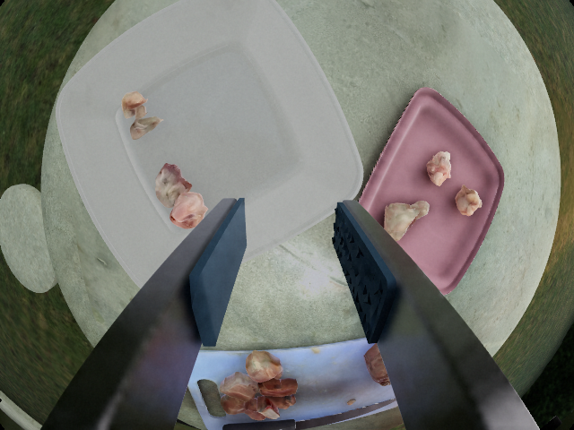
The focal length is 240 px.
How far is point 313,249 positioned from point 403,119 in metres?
0.139

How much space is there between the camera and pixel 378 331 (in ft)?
0.151

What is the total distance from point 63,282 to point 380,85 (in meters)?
0.386

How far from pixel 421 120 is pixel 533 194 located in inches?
10.64

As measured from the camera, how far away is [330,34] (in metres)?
0.172

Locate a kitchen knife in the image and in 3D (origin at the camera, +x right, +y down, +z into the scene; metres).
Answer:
(278, 423), at (-0.012, 0.283, 0.248)

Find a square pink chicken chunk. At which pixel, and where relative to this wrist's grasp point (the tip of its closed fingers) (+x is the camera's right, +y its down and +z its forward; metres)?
(247, 389), offset (-0.043, 0.187, 0.123)

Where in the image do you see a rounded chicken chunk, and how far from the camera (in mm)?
(263, 371), 203 mm

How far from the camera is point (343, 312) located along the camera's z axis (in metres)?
0.230

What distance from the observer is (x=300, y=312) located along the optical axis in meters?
0.223

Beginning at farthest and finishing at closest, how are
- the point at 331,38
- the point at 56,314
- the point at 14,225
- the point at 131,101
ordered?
the point at 56,314
the point at 14,225
the point at 331,38
the point at 131,101

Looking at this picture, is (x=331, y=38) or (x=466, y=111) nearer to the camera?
(x=331, y=38)

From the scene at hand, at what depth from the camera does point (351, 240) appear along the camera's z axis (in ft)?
0.217

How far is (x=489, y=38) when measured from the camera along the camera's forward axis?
0.605ft

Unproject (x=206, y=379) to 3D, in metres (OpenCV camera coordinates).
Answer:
(-0.092, 0.188, 0.226)

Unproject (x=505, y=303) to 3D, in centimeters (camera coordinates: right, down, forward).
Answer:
(37.5, 15.2, 28.2)

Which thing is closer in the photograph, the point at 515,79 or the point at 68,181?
the point at 68,181

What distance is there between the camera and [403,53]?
182 millimetres

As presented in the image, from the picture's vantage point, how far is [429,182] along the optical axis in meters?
0.209

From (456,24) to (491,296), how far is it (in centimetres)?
38.1
